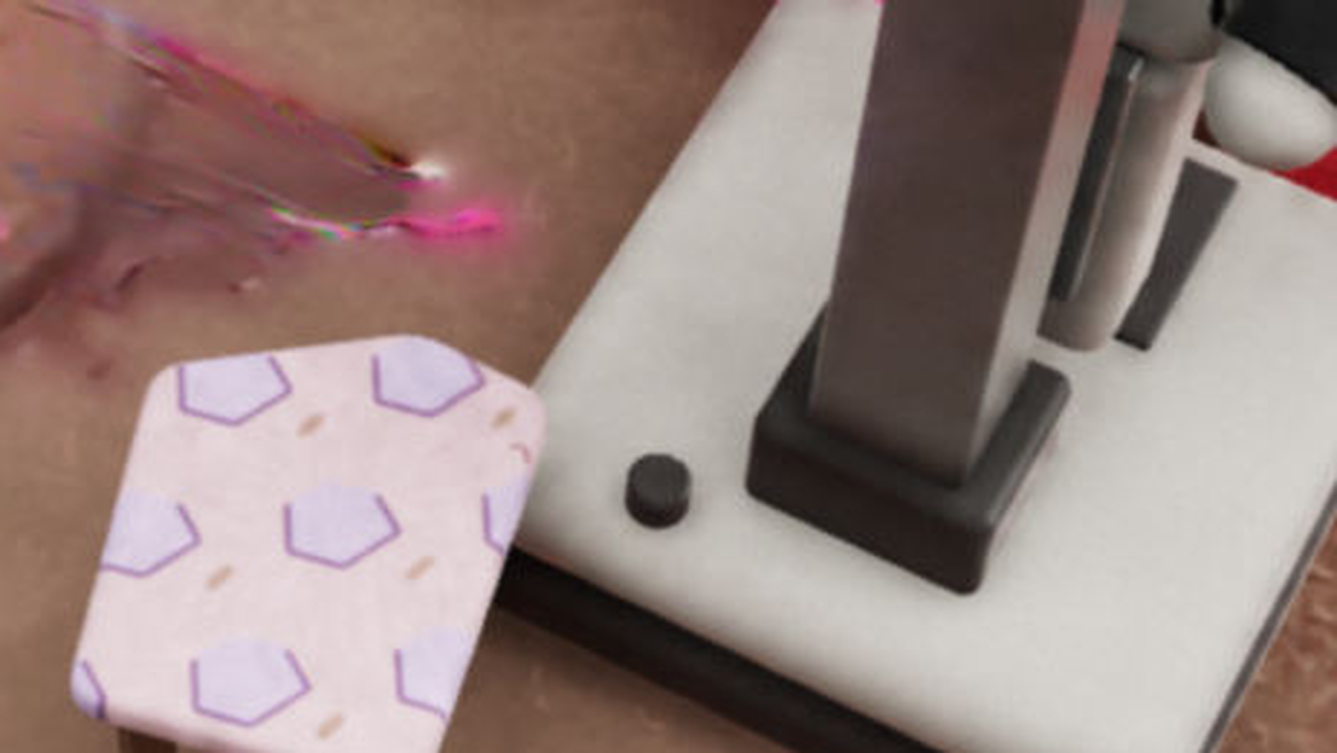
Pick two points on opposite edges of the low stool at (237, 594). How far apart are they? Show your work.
Real span ≈ 22.4 cm
Edge pixels: (101, 556), (468, 659)
Apparent span = √((468 - 101)² + (659 - 556)²) = 381 px
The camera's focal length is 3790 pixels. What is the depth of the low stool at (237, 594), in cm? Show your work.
Depth = focal length × real span / apparent span = 3790 × 22.4 / 381 = 222.8 cm
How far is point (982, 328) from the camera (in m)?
2.100
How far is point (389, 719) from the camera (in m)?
2.173
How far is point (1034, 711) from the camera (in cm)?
227.6
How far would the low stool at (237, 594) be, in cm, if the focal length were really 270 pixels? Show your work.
Depth = focal length × real span / apparent span = 270 × 22.4 / 381 = 15.9 cm
